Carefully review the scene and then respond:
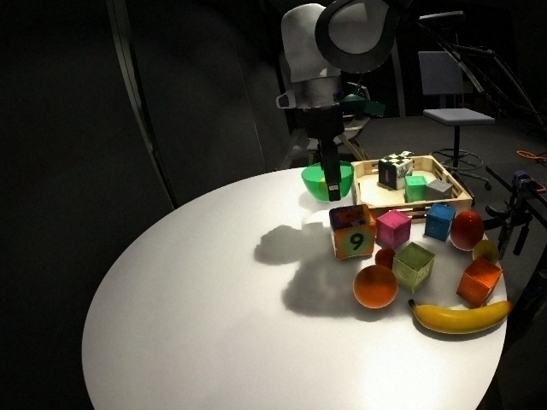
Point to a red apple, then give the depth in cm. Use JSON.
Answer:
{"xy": [461, 234], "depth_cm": 36.8}

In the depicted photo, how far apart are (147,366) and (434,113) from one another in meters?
2.266

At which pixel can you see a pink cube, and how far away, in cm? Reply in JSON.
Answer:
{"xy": [389, 233], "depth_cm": 45.4}

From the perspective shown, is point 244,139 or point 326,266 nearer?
point 326,266

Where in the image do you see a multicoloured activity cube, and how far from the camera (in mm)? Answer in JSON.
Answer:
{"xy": [345, 224], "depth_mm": 440}

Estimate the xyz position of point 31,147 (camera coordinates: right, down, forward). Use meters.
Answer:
(-0.721, -0.172, 0.466)

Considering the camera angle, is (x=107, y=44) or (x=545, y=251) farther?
(x=107, y=44)

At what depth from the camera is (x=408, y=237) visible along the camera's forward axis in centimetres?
46.5

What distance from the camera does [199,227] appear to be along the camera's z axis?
72.4cm

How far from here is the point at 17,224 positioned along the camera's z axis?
422 millimetres

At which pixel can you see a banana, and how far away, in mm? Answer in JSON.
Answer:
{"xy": [462, 322], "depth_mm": 243}

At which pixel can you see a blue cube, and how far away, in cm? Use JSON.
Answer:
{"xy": [441, 215], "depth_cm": 42.4}

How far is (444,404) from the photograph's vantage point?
180 mm

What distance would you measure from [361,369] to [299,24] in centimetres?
51.1

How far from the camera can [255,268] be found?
511mm

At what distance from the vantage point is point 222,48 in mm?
1728

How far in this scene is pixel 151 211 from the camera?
0.994 metres

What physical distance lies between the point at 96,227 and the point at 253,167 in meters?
1.641

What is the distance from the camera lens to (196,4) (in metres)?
1.299

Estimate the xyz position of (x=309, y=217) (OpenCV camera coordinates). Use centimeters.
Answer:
(9.5, 3.2, 64.0)

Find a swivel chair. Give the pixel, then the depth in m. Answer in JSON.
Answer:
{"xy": [465, 117], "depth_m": 1.391}

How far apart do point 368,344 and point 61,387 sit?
0.910 metres

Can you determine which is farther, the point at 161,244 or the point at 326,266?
the point at 161,244
